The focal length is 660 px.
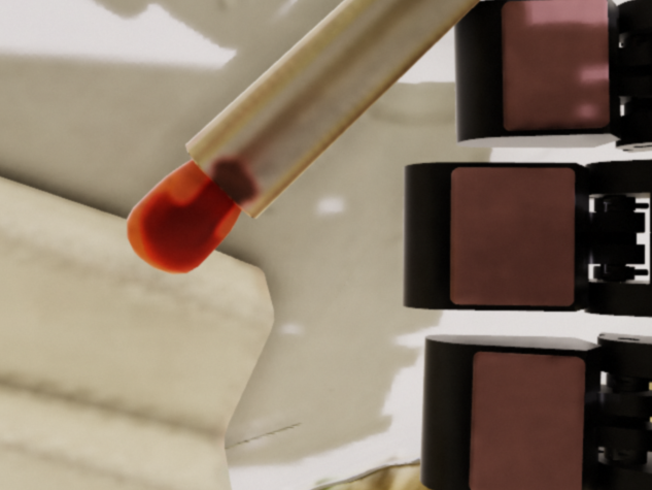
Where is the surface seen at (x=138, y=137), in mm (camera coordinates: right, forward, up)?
(-47, 163, 27)

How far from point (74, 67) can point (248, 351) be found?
0.080m

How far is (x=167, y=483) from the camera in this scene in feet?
0.496

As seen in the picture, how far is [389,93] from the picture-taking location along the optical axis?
0.578ft

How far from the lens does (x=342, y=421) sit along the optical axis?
8.82 inches

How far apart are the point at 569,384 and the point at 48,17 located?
131mm

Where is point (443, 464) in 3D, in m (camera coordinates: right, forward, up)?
(0.020, 0.113, -0.038)

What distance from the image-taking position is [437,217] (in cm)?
11.5

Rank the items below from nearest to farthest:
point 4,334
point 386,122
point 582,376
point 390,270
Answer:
point 582,376 → point 4,334 → point 386,122 → point 390,270

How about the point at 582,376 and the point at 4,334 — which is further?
the point at 4,334

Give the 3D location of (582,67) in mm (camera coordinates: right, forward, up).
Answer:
(47, 120, 32)

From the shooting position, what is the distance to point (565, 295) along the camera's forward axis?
11.2 cm

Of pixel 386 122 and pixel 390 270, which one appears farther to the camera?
pixel 390 270

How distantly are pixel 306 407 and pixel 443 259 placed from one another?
0.384 ft

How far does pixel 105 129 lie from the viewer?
0.159 meters

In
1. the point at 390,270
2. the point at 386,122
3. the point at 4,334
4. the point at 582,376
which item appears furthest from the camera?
the point at 390,270

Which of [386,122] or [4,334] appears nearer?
[4,334]

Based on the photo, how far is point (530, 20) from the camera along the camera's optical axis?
12.0cm

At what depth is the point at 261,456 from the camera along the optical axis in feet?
0.723

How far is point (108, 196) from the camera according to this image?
16.7 cm

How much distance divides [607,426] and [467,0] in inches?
3.12

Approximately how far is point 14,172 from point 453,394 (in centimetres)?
11.5
